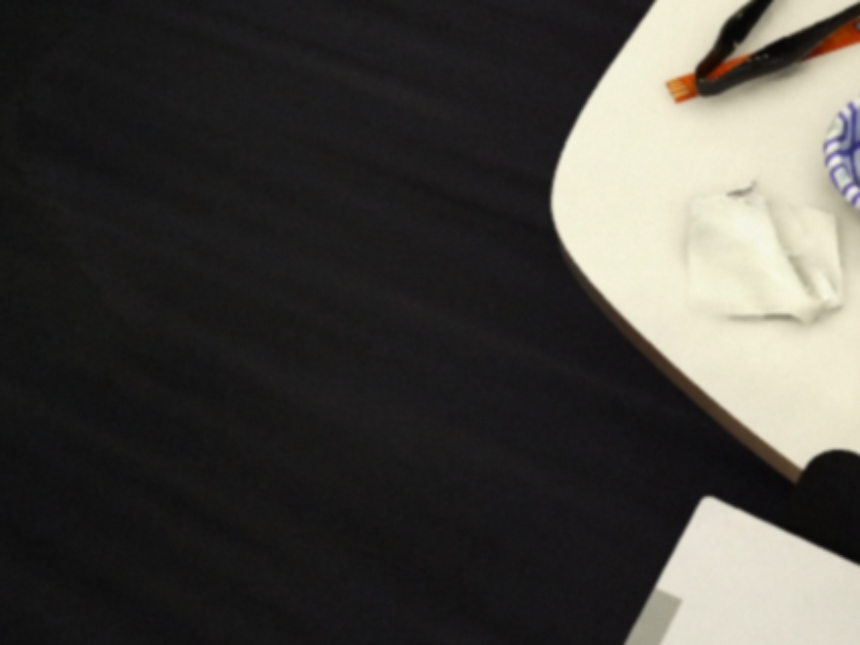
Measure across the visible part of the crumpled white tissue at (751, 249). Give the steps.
Real size ~ 11.1 cm
Opposite edges: (689, 252), (837, 247)
Size in pixels = sqrt((837 - 689)**2 + (252 - 247)**2) = 148 px
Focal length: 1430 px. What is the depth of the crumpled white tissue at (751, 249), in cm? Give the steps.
Depth = focal length * real size / size in pixels = 1430 * 11.1 / 148 = 107.2 cm
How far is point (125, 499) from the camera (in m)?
1.864
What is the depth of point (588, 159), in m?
1.160
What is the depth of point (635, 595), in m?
1.708
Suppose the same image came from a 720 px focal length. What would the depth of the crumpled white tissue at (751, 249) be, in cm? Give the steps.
Depth = focal length * real size / size in pixels = 720 * 11.1 / 148 = 54.0 cm
